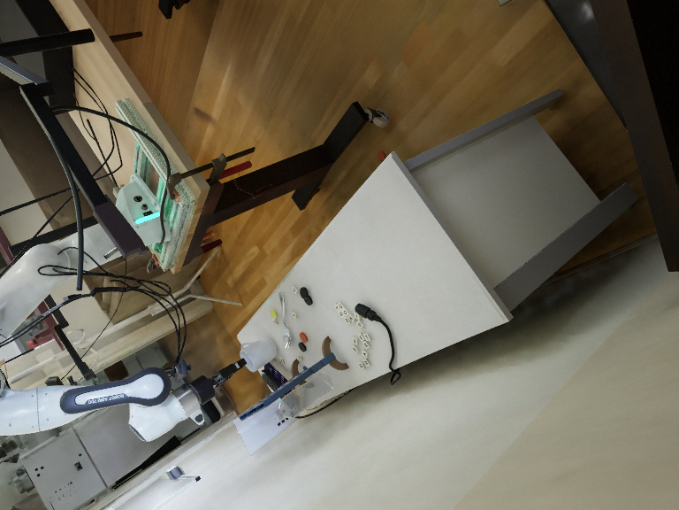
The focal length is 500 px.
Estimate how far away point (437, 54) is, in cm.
146.0
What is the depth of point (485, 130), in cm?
105.6
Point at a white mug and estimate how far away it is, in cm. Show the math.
Pixel: (254, 359)
Opposite edges: (252, 341), (265, 364)
Span in pixels = √((265 - 252)² + (364 - 341)²) = 26 px
Physical span ≈ 8.5 cm
Depth = focal length × physical span / span in pixels = 500 × 8.5 / 26 = 163.5 cm
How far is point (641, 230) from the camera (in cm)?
124.1
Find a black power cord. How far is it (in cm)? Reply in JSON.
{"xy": [373, 316], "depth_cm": 112.1}
